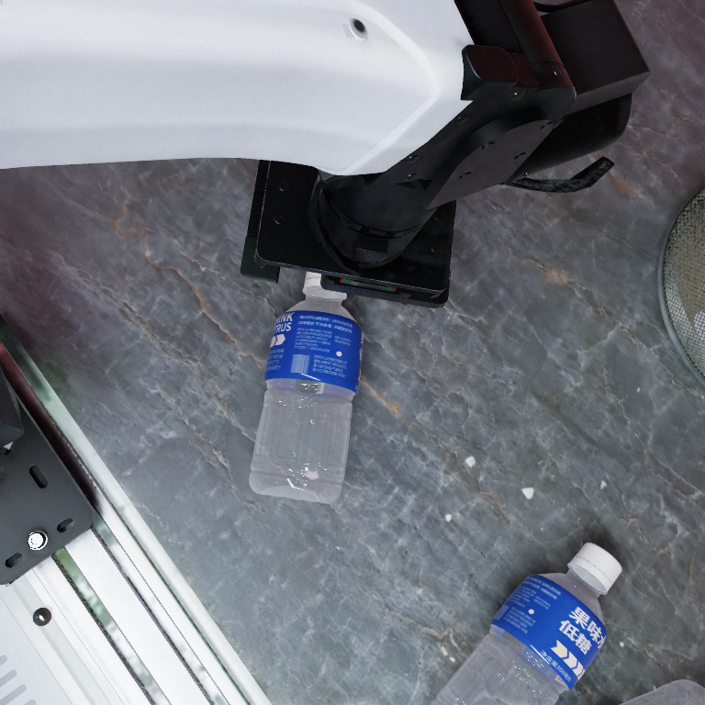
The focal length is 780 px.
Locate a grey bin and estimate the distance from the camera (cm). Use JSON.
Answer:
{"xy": [683, 344], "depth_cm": 61.1}

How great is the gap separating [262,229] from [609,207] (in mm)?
346

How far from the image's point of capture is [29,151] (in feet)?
0.55

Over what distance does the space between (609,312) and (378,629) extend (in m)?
0.30

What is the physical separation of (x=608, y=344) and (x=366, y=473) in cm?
21.5

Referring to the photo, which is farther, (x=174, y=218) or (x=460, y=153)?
(x=174, y=218)

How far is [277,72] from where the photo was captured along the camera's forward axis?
178mm

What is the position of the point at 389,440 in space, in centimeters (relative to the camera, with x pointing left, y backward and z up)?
(-2.7, -56.3, -6.3)

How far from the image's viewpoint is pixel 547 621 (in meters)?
0.50

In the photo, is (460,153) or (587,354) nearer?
(460,153)

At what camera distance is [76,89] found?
152 millimetres

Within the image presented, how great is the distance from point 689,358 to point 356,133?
0.47 metres

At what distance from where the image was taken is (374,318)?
1.898 feet

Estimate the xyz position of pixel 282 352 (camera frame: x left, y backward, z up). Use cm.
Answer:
(4.5, -50.8, 0.0)

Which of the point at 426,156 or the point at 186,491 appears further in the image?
the point at 186,491

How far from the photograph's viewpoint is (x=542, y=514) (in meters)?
0.57

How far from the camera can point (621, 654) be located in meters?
0.56

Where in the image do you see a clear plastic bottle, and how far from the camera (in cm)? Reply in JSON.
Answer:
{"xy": [303, 448], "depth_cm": 49.2}

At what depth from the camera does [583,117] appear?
13.01 inches
